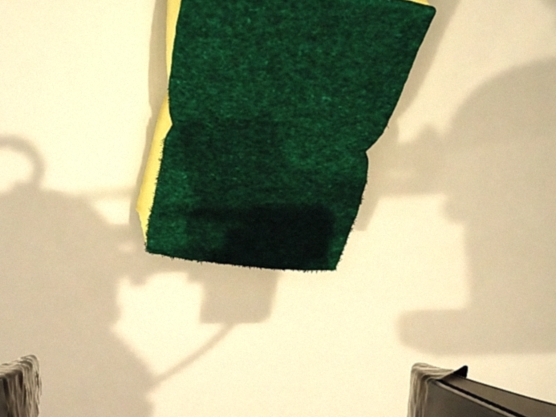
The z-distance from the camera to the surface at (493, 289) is 32.6 cm.
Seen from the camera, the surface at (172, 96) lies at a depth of 21.8 cm.
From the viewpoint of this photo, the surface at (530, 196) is 29.6 cm away.
